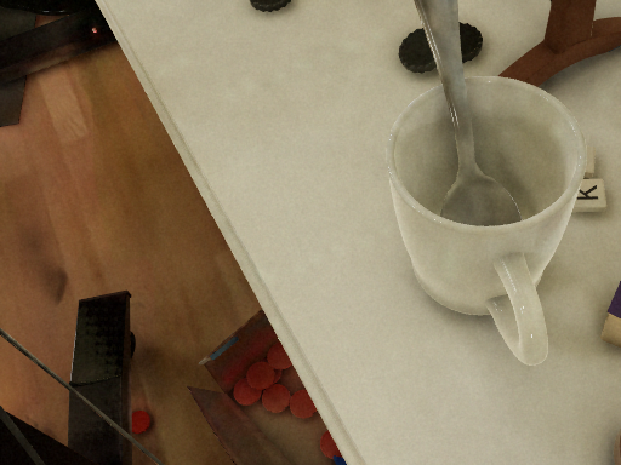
Along the viewing direction, how far away is the spot at pixel [203, 309]? Use a full sentence. -> Seen from the camera, the spot at pixel [203, 309] lies at a depth of 110.4 cm.
How much distance separates the camera from the grey spoon at [482, 210]? Use a full sentence. -> Judging by eye, the grey spoon at [482, 210] is 36.0 cm from the camera.
So how far away from us is the red disc at [278, 399] in this picture? Use a full sentence. -> The distance from the camera to the red disc at [278, 399] is 82.0 cm.
Tell me the distance from the viewpoint to the spot at pixel [223, 76]. Use a full sentence. -> In camera coordinates, the spot at pixel [223, 76] has a depth of 48.6 cm.
Give me the depth of the spot at pixel [614, 265]. Use a full sentence. -> The camera is separated from the spot at pixel [614, 265] by 37.3 cm.
The spot at pixel [330, 105] nearer to the lens than the spot at pixel [177, 415]? -> yep
